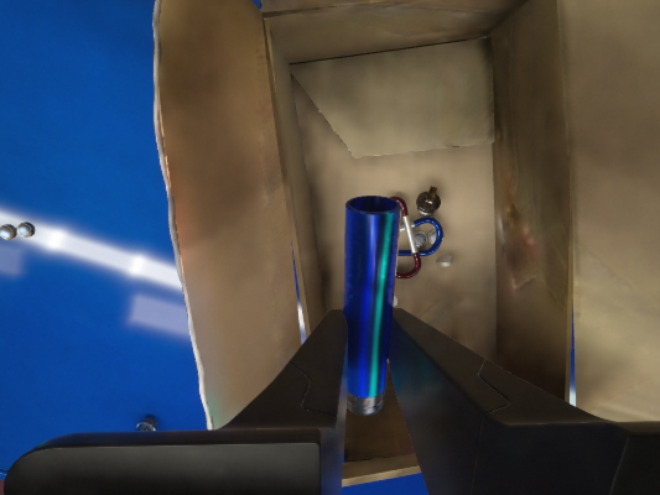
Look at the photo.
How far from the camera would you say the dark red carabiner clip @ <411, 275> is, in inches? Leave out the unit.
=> 8.4
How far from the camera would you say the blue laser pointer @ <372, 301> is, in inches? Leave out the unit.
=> 3.6
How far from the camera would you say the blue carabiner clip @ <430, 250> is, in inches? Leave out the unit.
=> 8.3
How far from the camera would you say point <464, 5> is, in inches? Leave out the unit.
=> 5.9
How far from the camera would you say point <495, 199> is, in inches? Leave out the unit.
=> 8.3
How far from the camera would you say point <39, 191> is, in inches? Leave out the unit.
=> 8.4
